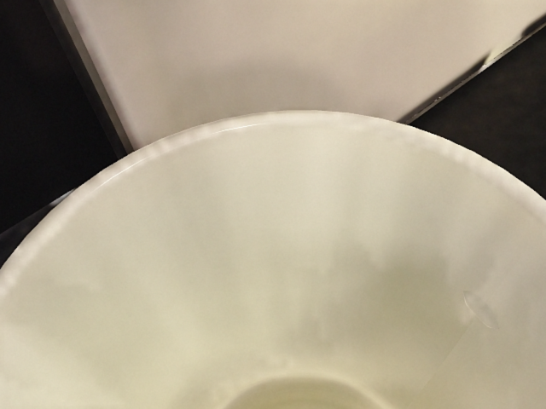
What's the camera's distance to the spot at pixel (299, 305)?
14.7 centimetres.

Which of the spot at pixel (319, 97) and the spot at pixel (23, 400) is at the front, depth-wise?
The spot at pixel (23, 400).

How far away from the viewer does the spot at pixel (252, 213) sit?
12.1 centimetres.

